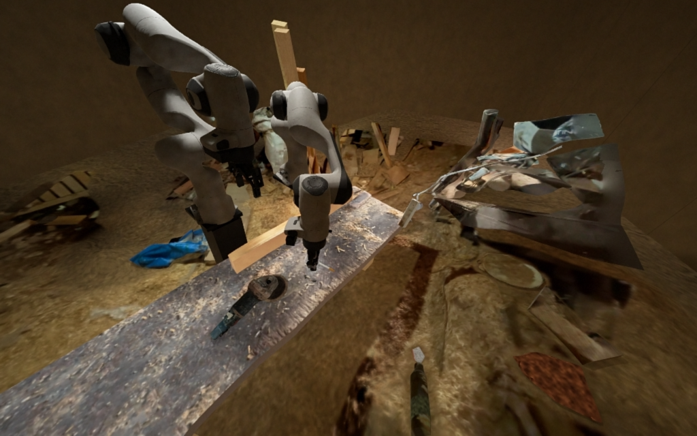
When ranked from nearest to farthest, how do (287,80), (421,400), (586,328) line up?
(421,400) → (586,328) → (287,80)

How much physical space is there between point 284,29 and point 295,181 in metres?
0.980

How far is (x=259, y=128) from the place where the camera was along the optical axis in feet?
6.572

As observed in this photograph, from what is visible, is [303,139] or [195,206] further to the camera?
[195,206]

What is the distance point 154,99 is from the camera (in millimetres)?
756

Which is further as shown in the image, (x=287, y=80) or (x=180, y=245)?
(x=180, y=245)

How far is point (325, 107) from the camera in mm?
841

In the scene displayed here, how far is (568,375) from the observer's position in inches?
24.36

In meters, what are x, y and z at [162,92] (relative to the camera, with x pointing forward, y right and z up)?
(0.756, -0.638, 0.430)

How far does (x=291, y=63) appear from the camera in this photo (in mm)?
1236

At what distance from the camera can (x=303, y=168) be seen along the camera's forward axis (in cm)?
128.3

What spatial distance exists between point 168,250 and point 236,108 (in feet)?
4.628

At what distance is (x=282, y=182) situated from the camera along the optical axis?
1347mm

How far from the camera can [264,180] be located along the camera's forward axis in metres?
2.316

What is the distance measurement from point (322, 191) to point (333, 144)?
22.9 centimetres

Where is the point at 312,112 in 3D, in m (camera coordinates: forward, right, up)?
(0.709, -0.115, 0.340)

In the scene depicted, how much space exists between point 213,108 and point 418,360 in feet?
3.530
